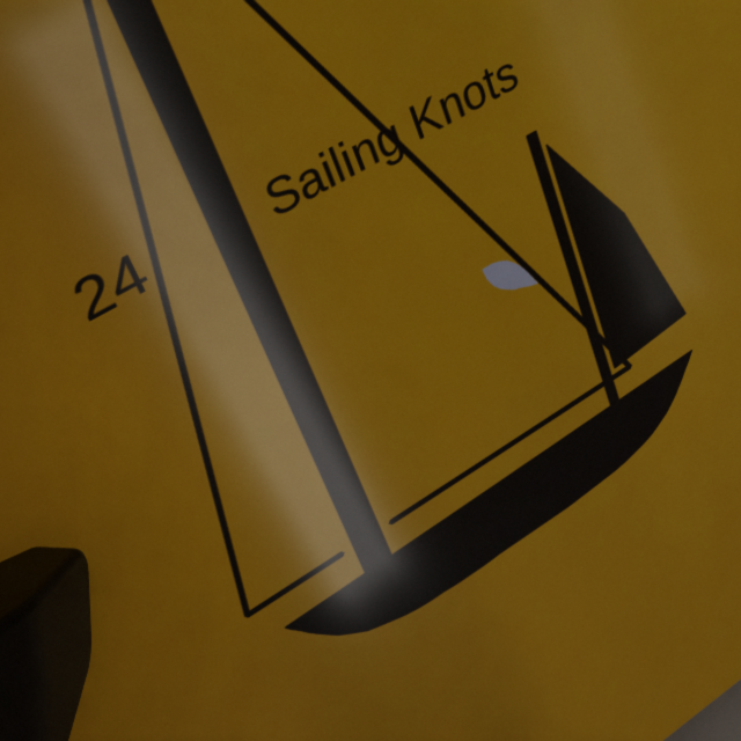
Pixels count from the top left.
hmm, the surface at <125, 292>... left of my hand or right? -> My answer: left.
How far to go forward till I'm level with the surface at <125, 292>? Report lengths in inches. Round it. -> 2 inches along the approach axis.
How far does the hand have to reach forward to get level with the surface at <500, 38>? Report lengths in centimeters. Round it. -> About 8 centimeters, forward only.
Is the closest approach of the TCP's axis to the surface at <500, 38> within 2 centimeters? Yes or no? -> no
